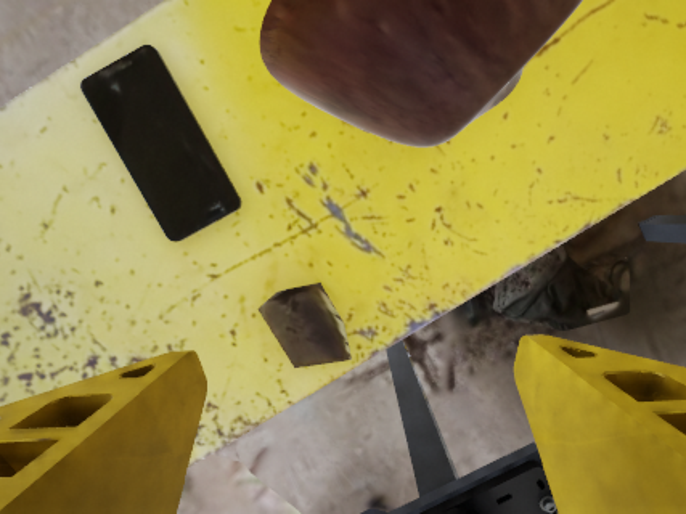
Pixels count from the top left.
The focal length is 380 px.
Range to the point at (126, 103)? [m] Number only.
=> 0.32
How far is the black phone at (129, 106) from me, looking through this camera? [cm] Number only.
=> 32
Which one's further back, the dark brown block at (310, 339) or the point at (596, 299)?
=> point at (596, 299)
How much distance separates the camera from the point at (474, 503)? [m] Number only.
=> 0.33
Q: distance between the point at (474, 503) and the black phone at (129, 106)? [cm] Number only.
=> 45
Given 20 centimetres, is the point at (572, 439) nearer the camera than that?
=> Yes.
